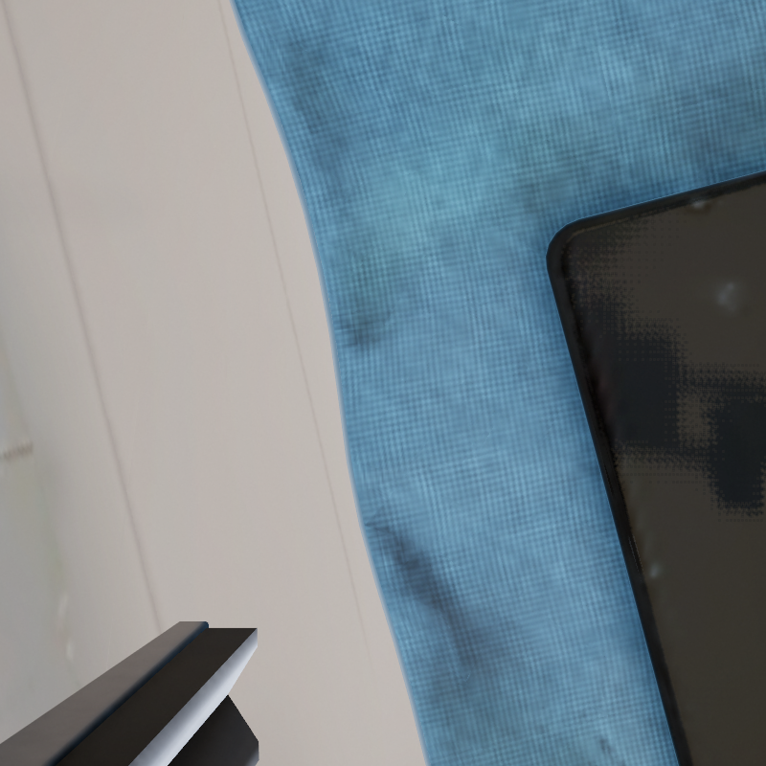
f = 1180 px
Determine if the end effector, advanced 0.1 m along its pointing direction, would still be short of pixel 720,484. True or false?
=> false
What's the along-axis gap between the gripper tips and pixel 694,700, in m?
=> 0.072
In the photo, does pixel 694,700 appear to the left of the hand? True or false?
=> false
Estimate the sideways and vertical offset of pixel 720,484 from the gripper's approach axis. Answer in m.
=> right: 0.036, up: 0.019
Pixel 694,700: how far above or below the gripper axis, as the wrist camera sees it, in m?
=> down: 0.031
